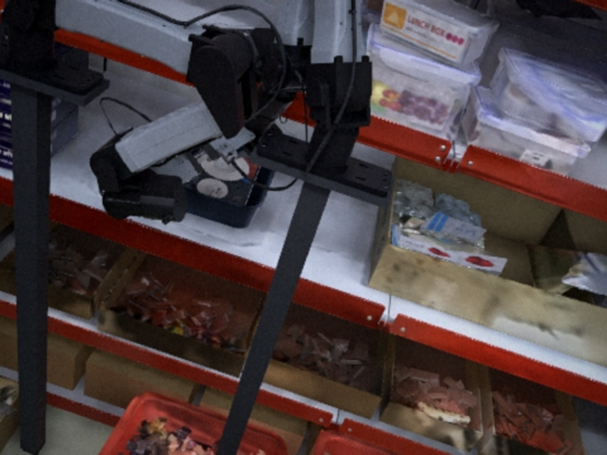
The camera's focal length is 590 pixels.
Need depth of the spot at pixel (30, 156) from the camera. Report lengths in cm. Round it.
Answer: 94cm
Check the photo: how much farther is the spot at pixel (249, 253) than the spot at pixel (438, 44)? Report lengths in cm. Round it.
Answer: 18cm
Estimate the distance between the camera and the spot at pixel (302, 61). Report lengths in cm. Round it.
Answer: 85cm
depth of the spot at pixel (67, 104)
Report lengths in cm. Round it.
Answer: 126cm
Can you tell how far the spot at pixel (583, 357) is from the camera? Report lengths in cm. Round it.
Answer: 120cm
